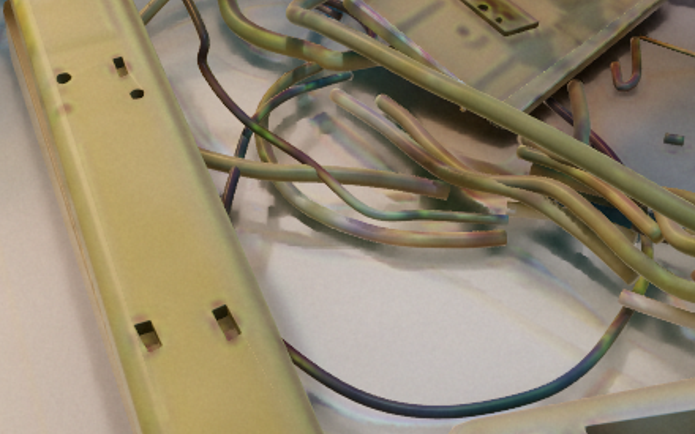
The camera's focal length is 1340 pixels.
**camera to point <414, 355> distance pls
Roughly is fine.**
Somewhere near 14in.

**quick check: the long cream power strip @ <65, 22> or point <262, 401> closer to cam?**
Closer: point <262, 401>

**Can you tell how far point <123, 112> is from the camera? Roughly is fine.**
Maybe 14in.

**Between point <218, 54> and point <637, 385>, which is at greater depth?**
Probably point <218, 54>.

